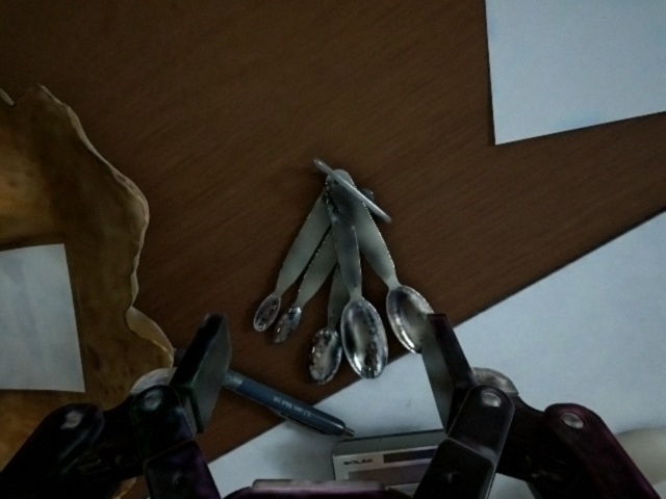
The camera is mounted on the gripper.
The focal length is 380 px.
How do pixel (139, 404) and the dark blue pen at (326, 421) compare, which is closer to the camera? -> Pixel (139, 404).
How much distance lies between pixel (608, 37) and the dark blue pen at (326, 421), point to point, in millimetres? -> ~267 millimetres.
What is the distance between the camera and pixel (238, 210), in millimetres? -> ~213 millimetres.
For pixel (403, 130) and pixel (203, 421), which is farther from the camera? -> Pixel (403, 130).
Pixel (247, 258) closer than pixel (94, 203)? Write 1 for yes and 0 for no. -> 0
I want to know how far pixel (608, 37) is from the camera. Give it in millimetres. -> ~193 millimetres.
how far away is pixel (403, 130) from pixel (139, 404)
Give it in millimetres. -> ~172 millimetres.
